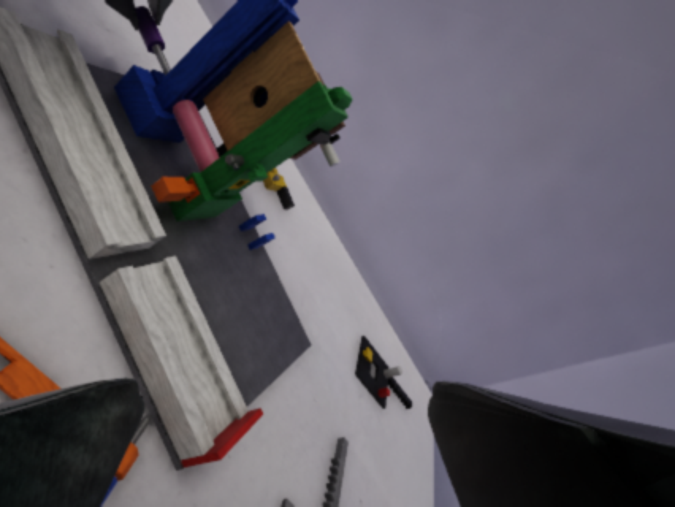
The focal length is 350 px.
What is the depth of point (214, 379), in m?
0.29
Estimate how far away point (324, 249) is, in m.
0.64
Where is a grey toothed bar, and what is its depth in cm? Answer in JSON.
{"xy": [341, 463], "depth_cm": 41.0}
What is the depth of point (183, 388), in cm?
25.9
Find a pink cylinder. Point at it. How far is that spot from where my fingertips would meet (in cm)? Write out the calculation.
Where the fingertips would meet: pixel (285, 378), depth ≈ 10.2 cm
Pink cylinder: pixel (184, 114), depth ≈ 35.1 cm
Forward = object depth - fingertip depth = 35.1 - 10.2 = 24.9 cm
Right of the fingertips ≈ -11.4 cm
Down from the fingertips ≈ -17.3 cm
Total distance = √(forward² + right² + down²) = √(24.9² + (-11.4)² + (-17.3)²) = 32.4 cm
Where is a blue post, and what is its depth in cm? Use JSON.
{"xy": [200, 76], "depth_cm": 33.5}
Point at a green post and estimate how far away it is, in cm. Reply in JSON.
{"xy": [308, 119], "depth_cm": 29.4}
